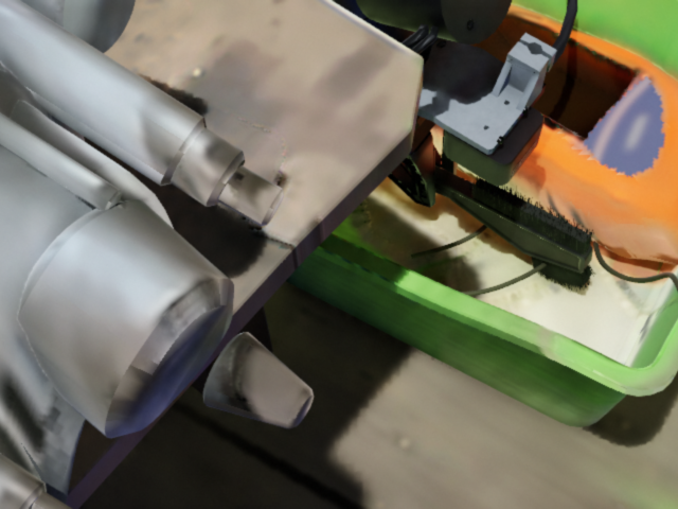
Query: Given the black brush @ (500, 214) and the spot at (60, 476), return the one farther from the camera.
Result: the black brush @ (500, 214)
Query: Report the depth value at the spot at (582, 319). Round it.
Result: about 70 centimetres
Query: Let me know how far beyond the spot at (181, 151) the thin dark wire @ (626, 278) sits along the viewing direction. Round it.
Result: about 32 centimetres
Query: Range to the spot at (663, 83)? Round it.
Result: about 69 centimetres
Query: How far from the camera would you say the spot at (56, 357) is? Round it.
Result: about 31 centimetres
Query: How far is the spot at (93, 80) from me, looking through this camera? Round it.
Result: about 34 centimetres
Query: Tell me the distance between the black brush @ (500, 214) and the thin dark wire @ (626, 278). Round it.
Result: about 8 centimetres
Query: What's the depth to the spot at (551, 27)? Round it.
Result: about 72 centimetres
